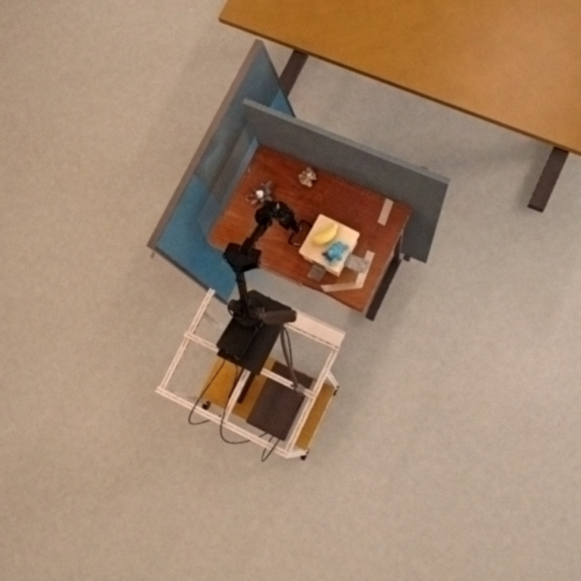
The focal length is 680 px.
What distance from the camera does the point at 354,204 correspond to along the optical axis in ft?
7.730

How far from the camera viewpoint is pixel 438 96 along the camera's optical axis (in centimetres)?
239.5

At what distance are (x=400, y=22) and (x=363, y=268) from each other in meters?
0.935

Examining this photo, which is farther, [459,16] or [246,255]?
[459,16]

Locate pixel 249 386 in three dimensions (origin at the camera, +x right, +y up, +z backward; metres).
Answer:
(-0.170, -0.394, -2.785)

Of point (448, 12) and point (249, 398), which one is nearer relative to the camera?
point (448, 12)

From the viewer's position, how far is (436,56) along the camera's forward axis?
2430 millimetres

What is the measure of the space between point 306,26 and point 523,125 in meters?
0.870

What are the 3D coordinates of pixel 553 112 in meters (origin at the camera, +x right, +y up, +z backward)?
(0.905, 0.614, -2.332)

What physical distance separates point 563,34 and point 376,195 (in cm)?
87.9

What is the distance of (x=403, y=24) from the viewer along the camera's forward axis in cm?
247.4

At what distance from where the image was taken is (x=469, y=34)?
2.433 metres

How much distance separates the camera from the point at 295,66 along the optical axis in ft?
10.706

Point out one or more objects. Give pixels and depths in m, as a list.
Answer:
- drawer box [346,236]: 2.229 m

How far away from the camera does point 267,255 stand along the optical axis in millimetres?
2354

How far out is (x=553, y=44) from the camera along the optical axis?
2386 millimetres

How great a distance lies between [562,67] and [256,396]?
1690 millimetres

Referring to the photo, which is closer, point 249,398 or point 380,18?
point 380,18
